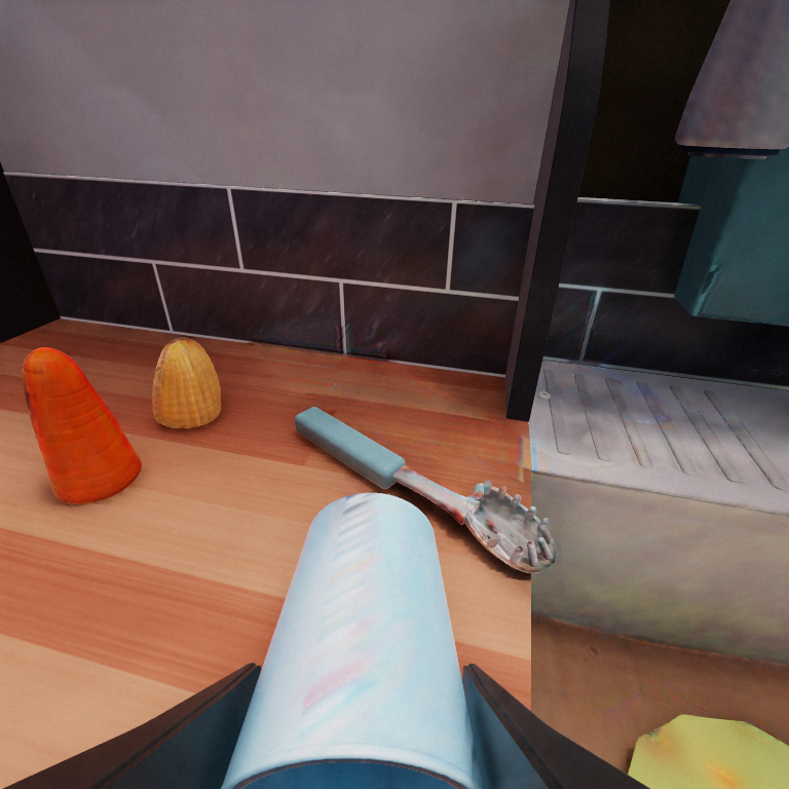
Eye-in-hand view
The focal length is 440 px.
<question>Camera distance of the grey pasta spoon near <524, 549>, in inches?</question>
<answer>approx. 6.1 in</answer>
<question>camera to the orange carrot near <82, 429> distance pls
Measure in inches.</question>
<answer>approx. 6.1 in</answer>
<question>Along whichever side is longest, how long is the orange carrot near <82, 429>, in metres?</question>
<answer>approx. 0.058 m</answer>
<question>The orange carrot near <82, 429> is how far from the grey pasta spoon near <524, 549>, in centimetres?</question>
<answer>approx. 16.3 cm</answer>
